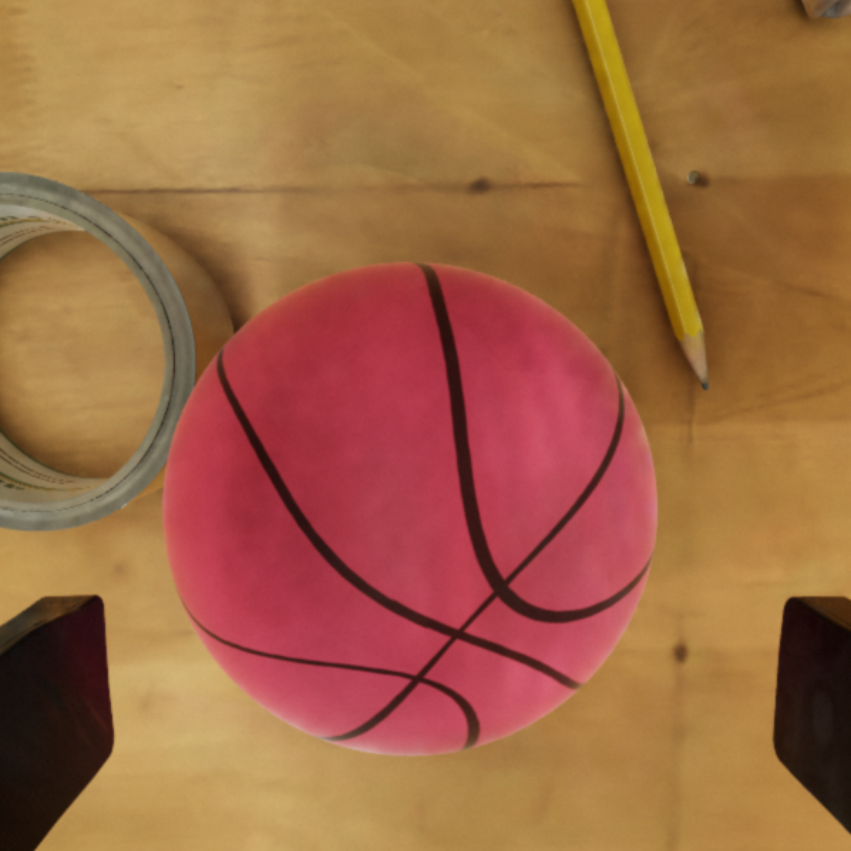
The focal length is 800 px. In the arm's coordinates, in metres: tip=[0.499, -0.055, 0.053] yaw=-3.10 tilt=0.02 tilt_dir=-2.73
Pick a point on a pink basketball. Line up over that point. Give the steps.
Pink basketball: at (393, 524)
Where the gripper would land: (431, 573)
Gap right in the image ≈ -0.007 m
Gap up in the image ≈ 0.009 m
Image right, in the arm's axes = (cos(yaw), sin(yaw)) = (cos(-3.10), sin(-3.10)) = (-0.999, -0.042)
Image up, in the arm's axes = (-sin(yaw), cos(yaw)) = (0.042, -0.999)
Move = gap right × image right + gap up × image up = -0.007 × (-0.999, -0.042) + 0.009 × (0.042, -0.999) = (0.007, -0.009) m
Target = tip + move = (0.499, -0.055) + (0.007, -0.009) = (0.506, -0.064) m
Length of the move = √(0.007² + (-0.009)²) = 0.011 m
Already lined up (within 0.02 m)? 0.011 < 0.02, so yes
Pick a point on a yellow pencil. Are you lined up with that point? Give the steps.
Yellow pencil: at (656, 212)
Where the gripper would land: (431, 573)
Gap right in the image ≈ 0.072 m
Gap up in the image ≈ 0.081 m
Image right, in the arm's axes = (cos(yaw), sin(yaw)) = (cos(-3.10), sin(-3.10)) = (-0.999, -0.042)
Image up, in the arm's axes = (-sin(yaw), cos(yaw)) = (0.042, -0.999)
Move = gap right × image right + gap up × image up = 0.072 × (-0.999, -0.042) + 0.081 × (0.042, -0.999) = (-0.069, -0.084) m
Target = tip + move = (0.499, -0.055) + (-0.069, -0.084) = (0.430, -0.139) m
Length of the move = √((-0.069)² + (-0.084)²) = 0.109 m
Lined up (within 0.02 m)? 0.109 ≥ 0.02, so no
